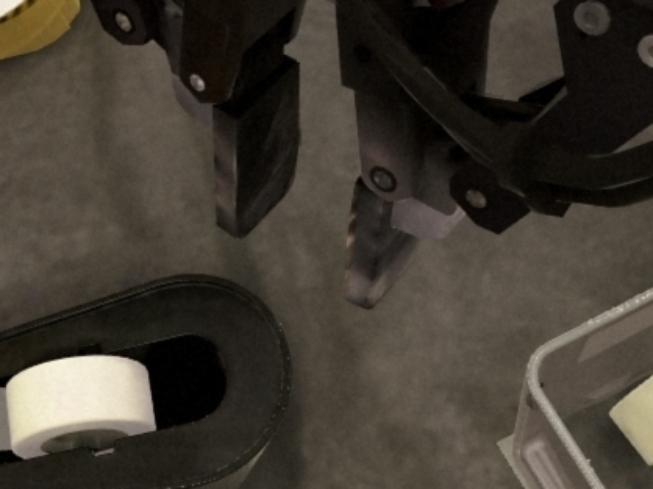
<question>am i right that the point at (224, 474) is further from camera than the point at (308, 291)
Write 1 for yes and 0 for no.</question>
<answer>0</answer>
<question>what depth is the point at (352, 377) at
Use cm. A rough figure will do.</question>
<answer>About 40 centimetres</answer>
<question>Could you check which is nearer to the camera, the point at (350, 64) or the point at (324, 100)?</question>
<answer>The point at (350, 64)</answer>
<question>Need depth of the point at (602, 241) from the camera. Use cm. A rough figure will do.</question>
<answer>About 42 centimetres</answer>
